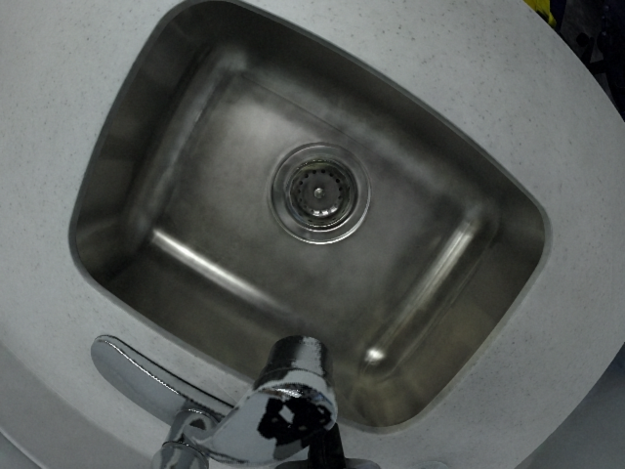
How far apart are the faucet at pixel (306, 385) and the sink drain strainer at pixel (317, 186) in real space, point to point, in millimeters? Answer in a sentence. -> I get 331 millimetres.
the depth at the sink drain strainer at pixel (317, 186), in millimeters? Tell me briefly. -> About 386 millimetres.
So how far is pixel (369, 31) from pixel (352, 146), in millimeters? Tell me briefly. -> Just about 168 millimetres.
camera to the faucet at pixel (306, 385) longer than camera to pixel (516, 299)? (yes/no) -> no
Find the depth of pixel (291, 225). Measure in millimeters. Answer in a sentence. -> Pixel (291, 225) sits about 366 millimetres away.
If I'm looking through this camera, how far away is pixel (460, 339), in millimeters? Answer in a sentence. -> I'd say 287 millimetres.
